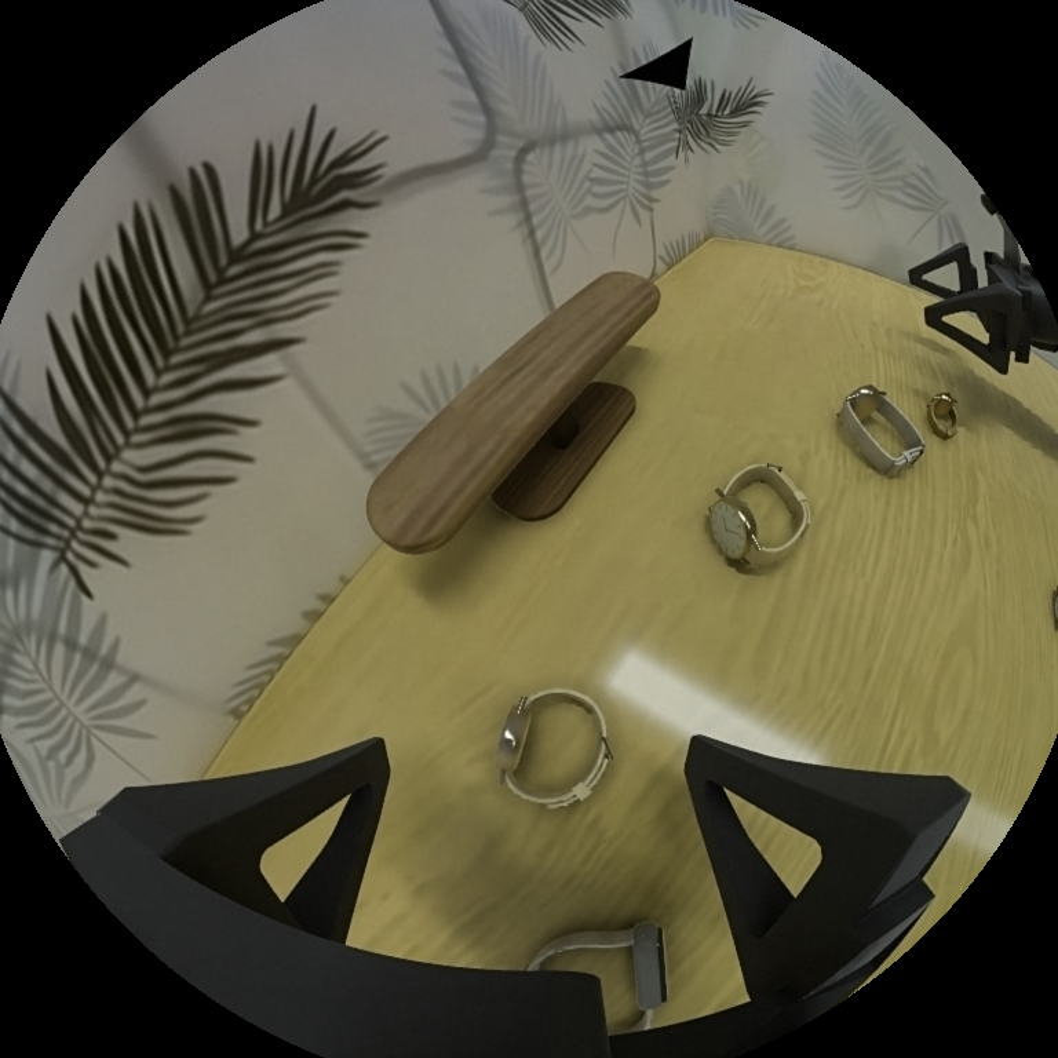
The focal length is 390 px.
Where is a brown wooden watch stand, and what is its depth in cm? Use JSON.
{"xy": [566, 427], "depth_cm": 24.4}
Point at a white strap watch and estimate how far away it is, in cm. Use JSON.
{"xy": [864, 407], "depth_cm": 18.7}
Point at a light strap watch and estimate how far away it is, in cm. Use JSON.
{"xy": [504, 765], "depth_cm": 13.9}
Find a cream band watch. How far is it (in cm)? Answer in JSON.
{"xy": [732, 521], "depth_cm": 17.1}
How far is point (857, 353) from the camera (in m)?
0.237
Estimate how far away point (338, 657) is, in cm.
22.1
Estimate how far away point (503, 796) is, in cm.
15.3
